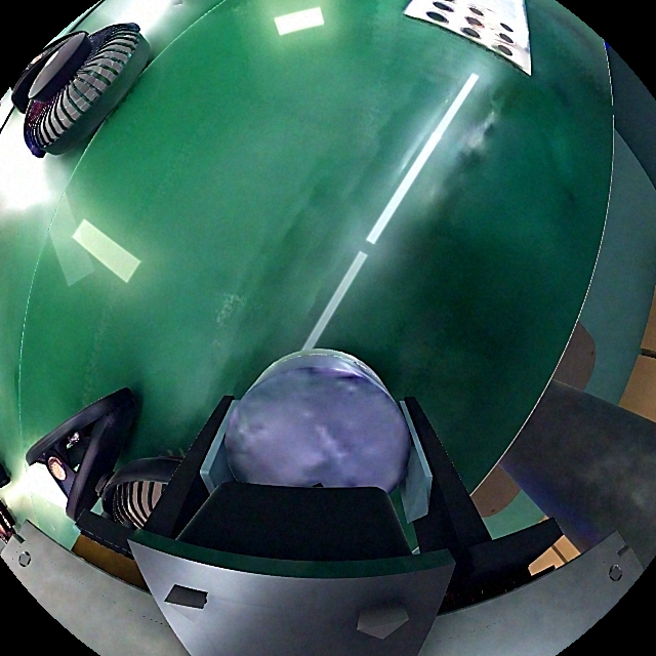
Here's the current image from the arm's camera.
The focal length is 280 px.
Q: distance between the black fan near x=92, y=125 and point x=473, y=89? A rough figure will do.

30 cm

Distance of the black fan near x=92, y=125 from the lens? A rough figure will do.

12 cm

Let me know the depth of point x=290, y=461. A rough figure will do.

8 cm

Say the depth of point x=413, y=327. A rough figure will do.

15 cm

Distance of point x=473, y=89 from camera < 30 cm? (Y/N)

Y

is point x=148, y=254 further away than 6 cm from cam
(Y/N)

Y

Relative to the camera, is point x=374, y=463 nearer than point x=48, y=212? (Y/N)

Y

